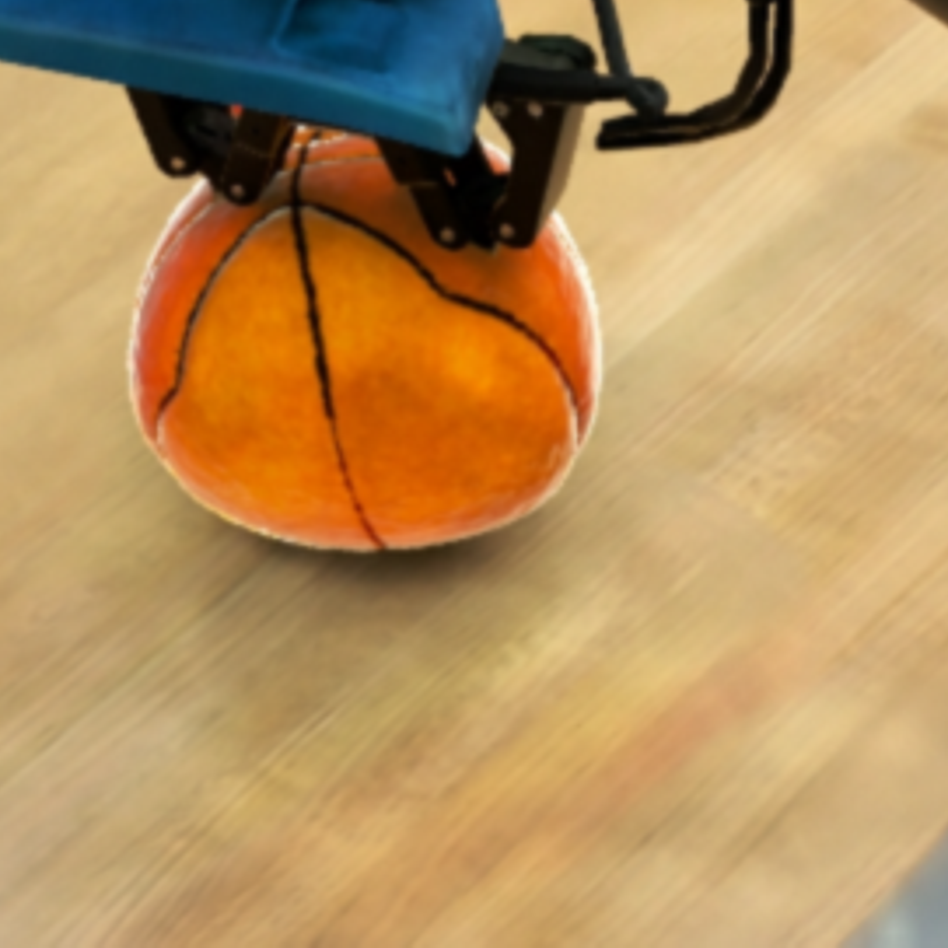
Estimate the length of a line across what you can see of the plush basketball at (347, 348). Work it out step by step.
Real size ≈ 13.5 cm
Edges: (145, 273), (587, 439)
Size in the image = √((587 - 145)² + (439 - 273)²) = 472 px
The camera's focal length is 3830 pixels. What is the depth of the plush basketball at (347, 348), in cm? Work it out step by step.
Distance from the camera = focal length · real size / size in the image = 3830 · 13.5 / 472 = 109.5 cm
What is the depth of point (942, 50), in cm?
131.3
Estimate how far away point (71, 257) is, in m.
1.261
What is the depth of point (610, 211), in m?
1.263
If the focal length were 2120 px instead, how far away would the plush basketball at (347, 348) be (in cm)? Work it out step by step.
Distance from the camera = focal length · real size / size in the image = 2120 · 13.5 / 472 = 60.6 cm
